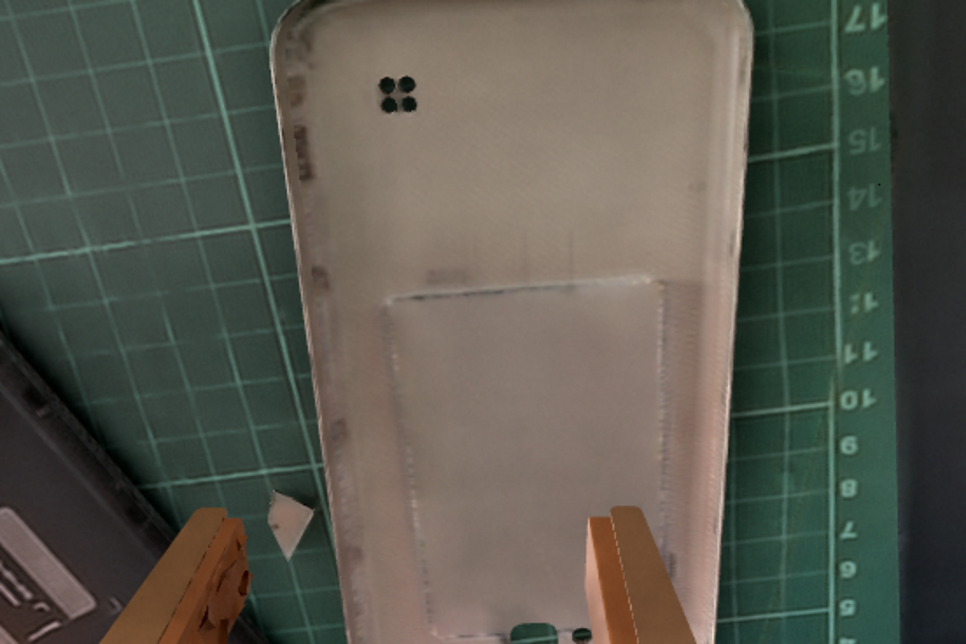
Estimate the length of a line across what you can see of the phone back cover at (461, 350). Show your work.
Actual size ~ 7.7 cm
Opposite edges: (309, 357), (734, 339)
Apparent size = sqrt((734 - 309)**2 + (357 - 339)**2) = 425 px
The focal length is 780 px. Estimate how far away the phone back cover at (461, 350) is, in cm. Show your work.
Distance = focal length * actual size / apparent size = 780 * 7.7 / 425 = 14.1 cm
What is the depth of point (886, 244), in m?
0.14
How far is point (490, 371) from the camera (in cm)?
14.5
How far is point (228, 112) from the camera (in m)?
0.13
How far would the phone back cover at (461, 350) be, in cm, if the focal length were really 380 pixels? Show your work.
Distance = focal length * actual size / apparent size = 380 * 7.7 / 425 = 6.9 cm
